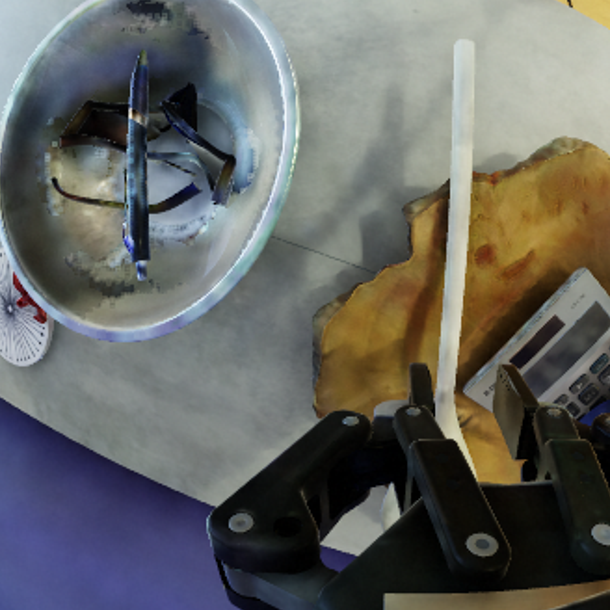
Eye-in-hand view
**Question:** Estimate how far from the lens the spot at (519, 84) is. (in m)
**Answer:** Approximately 0.213 m

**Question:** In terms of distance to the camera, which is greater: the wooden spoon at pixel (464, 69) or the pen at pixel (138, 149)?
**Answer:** The pen

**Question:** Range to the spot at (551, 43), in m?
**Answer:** Approximately 0.202 m

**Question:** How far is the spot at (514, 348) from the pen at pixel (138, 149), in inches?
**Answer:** Approximately 9.2 in

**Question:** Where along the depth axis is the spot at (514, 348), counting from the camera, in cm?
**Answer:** Approximately 20.6 cm

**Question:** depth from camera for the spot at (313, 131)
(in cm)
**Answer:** Approximately 24.6 cm

